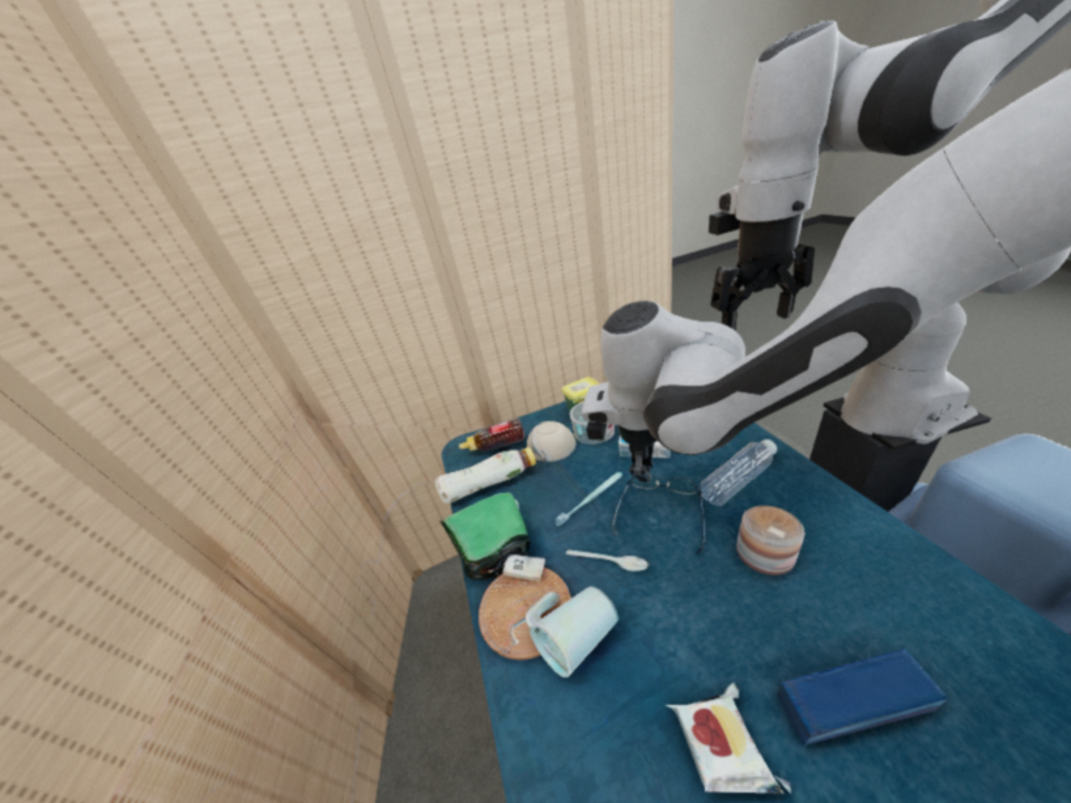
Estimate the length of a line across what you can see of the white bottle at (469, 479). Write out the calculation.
Actual size ≈ 20.0 cm
Edges: (438, 492), (525, 457)
Size in pixels = √((525 − 438)² + (492 − 457)²) = 94 px
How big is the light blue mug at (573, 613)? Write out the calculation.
Actual size ≈ 12.2 cm
Edges: (539, 652), (596, 588)
Size in pixels = √((596 − 539)² + (652 − 588)²) = 86 px
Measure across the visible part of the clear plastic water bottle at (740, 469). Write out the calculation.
Actual size ≈ 15.8 cm
Edges: (704, 499), (768, 447)
Size in pixels = √((768 − 704)² + (499 − 447)²) = 82 px
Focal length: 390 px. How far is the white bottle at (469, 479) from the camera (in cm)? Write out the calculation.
Distance = focal length × actual size ÷ size in pixels = 390 × 20.0 ÷ 94 = 83.0 cm
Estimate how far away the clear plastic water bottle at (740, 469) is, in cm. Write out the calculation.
Distance = focal length × actual size ÷ size in pixels = 390 × 15.8 ÷ 82 = 75.1 cm
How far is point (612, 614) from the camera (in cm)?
55.5
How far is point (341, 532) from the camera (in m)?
1.197
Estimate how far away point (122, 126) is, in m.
0.759
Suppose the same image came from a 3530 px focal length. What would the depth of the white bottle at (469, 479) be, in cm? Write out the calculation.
Distance = focal length × actual size ÷ size in pixels = 3530 × 20.0 ÷ 94 = 751.1 cm
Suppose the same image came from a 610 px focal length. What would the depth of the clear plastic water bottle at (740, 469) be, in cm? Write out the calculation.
Distance = focal length × actual size ÷ size in pixels = 610 × 15.8 ÷ 82 = 117.5 cm
